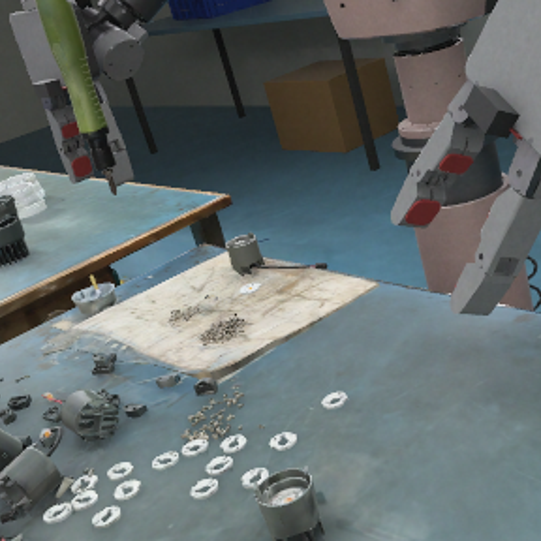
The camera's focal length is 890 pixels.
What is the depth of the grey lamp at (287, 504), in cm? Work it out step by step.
Real span: about 5.3 cm
Edges: (280, 471), (294, 535)
Apparent span = sqrt((294 - 280)^2 + (535 - 471)^2) = 66 px
Distance from the camera = focal length * real span / apparent span = 890 * 5.3 / 66 = 71.5 cm
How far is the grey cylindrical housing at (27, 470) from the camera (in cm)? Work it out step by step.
Real span: about 4.4 cm
Edges: (15, 458), (48, 491)
Apparent span = sqrt((48 - 15)^2 + (491 - 458)^2) = 47 px
Distance from the camera = focal length * real span / apparent span = 890 * 4.4 / 47 = 83.3 cm
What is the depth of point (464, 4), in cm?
113.0
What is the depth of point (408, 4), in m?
1.130
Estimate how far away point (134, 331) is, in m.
1.137
